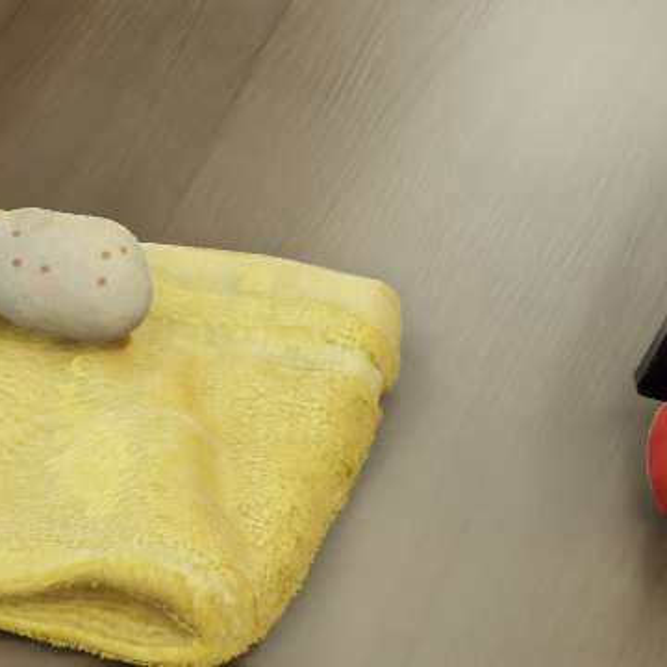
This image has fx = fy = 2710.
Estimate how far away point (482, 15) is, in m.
1.064
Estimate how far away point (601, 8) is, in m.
1.066
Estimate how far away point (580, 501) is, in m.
0.854
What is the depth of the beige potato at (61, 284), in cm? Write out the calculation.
Physical size ≈ 3.9 cm
Opposite edges: (54, 335), (72, 215)
Size in the image = √((72 − 54)² + (335 − 215)²) = 121 px
Depth = focal length × physical size ÷ size in the image = 2710 × 3.9 ÷ 121 = 87.3 cm
